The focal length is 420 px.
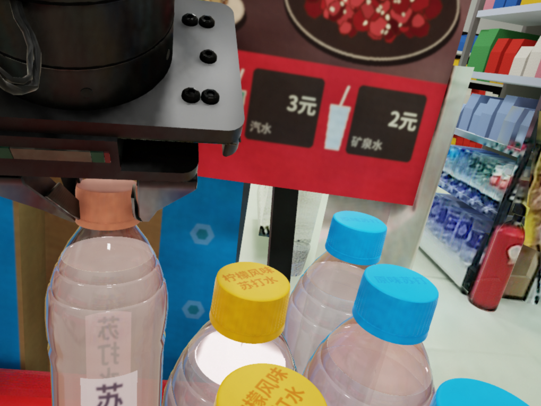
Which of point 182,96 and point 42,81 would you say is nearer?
point 42,81

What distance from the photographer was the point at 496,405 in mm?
114

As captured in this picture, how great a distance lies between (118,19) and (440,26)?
206 millimetres

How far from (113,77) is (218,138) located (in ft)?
0.11

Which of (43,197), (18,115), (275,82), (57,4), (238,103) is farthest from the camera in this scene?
(275,82)

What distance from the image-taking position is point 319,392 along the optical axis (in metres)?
0.12

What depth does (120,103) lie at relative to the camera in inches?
4.79

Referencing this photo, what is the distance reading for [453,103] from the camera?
25.3cm

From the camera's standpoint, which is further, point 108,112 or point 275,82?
point 275,82

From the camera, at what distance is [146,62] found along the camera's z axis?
11.8cm

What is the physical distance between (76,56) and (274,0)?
158mm

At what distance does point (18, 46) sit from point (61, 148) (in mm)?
31

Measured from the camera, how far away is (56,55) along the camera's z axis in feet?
0.33

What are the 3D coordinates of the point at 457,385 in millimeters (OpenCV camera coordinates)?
(52, 51, 119)

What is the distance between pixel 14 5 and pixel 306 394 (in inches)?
4.61

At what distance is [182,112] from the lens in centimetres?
12.6

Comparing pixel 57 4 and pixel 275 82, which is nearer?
pixel 57 4

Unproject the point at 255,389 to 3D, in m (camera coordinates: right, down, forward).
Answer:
(-0.004, 0.050, 0.112)

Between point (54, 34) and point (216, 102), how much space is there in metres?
0.05

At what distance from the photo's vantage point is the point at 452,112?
9.97 inches

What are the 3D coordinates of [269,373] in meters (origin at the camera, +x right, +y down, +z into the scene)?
(0.000, 0.048, 0.119)

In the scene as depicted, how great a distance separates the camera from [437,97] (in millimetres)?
258

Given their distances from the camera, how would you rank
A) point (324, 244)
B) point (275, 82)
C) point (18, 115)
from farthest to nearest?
point (324, 244) > point (275, 82) > point (18, 115)
